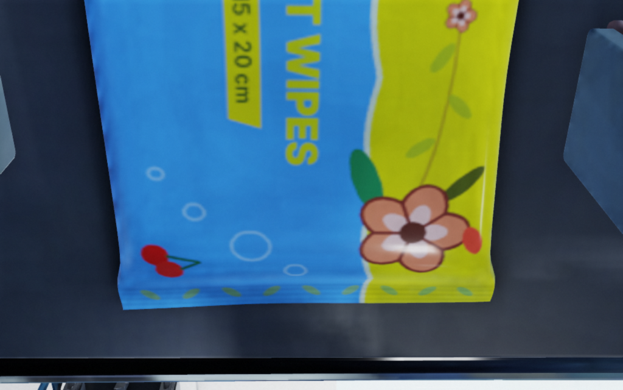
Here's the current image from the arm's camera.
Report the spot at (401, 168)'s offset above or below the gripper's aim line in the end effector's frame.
down: 1.1 inches
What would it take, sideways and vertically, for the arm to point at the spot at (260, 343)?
left: 0.4 inches; down: 3.4 inches
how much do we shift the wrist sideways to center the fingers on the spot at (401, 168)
right: 0.9 inches
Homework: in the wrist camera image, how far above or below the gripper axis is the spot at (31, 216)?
down: 1.9 inches
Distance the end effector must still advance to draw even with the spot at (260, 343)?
around 1.4 inches
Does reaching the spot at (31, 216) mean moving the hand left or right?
left
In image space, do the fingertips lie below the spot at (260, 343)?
no
